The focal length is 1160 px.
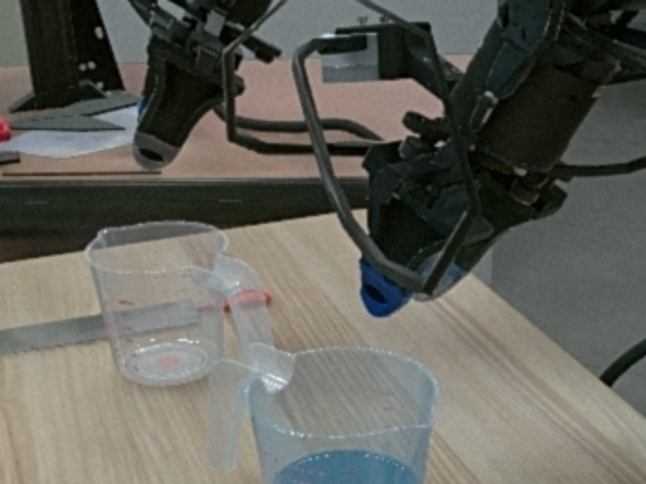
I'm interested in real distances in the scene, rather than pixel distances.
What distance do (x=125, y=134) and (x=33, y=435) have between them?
0.63 metres

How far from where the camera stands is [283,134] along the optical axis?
4.127 feet

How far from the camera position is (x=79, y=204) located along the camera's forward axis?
45.15 inches

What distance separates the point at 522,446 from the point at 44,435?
0.29m

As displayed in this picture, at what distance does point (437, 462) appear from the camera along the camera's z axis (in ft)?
2.16

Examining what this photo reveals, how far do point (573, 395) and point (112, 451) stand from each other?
0.940ft

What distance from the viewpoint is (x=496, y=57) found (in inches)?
19.93

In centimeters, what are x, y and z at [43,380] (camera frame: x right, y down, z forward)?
(-18.9, 9.4, 77.5)

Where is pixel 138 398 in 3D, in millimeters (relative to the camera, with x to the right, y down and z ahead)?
(-120, 102, 745)

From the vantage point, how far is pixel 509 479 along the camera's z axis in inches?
25.14

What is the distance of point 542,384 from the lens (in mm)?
741

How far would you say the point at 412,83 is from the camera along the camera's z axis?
57.08 inches

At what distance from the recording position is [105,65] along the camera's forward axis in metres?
1.46

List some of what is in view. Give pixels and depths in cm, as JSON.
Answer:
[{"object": "flat grey metal utensil", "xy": [48, 336], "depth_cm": 83.6}]
